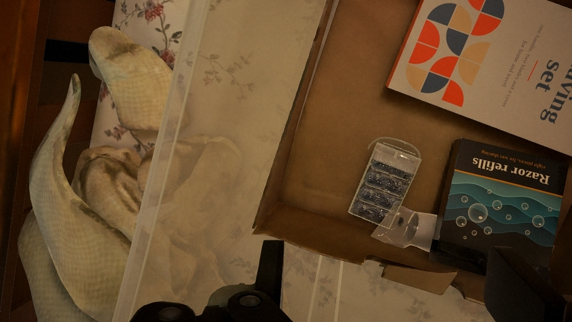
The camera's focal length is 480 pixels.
Straight-line distance, the small clear plastic packet at pixel (406,231) to the clear razor cartridge pack at pixel (384,192): 4 centimeters.
The actual distance between the spot at pixel (10,100) and the spot at pixel (481,288) is close to 43 centimeters.
The small clear plastic packet at pixel (406,231) sits 45 centimeters from the camera.
The clear razor cartridge pack at pixel (384,192) sits 47 centimeters from the camera.
The spot at pixel (19,88) appears at a camera distance of 42 centimeters.
In camera coordinates, the spot at pixel (441,143) has a depth of 47 centimeters.
Of the spot at pixel (10,100) and the spot at pixel (75,44), the one sitting further away is the spot at pixel (75,44).
The estimated depth of the spot at pixel (161,91) from the camera is 48 centimeters.
